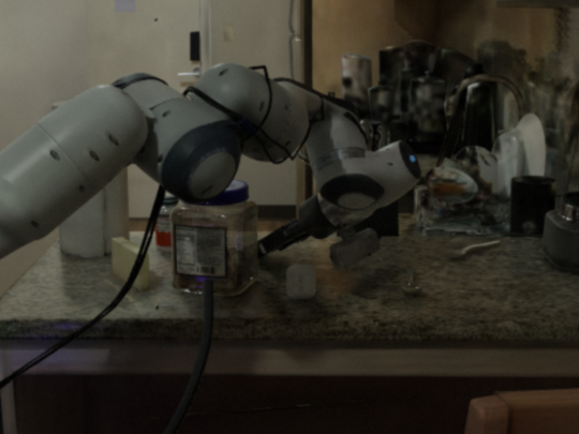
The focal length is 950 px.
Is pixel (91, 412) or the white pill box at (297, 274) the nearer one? the white pill box at (297, 274)
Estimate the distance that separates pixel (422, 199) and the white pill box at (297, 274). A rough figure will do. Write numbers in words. ninety-nine centimetres
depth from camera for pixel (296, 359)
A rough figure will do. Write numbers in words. one hundred forty-seven centimetres
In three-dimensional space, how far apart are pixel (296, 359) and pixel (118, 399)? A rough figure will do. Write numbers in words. sixty-five centimetres
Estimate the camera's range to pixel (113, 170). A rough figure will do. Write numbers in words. one hundred thirteen centimetres
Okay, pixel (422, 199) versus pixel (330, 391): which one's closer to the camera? pixel (330, 391)
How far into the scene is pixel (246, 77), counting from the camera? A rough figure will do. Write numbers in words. one hundred twenty-three centimetres
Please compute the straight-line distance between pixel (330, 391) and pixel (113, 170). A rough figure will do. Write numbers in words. ninety-eight centimetres
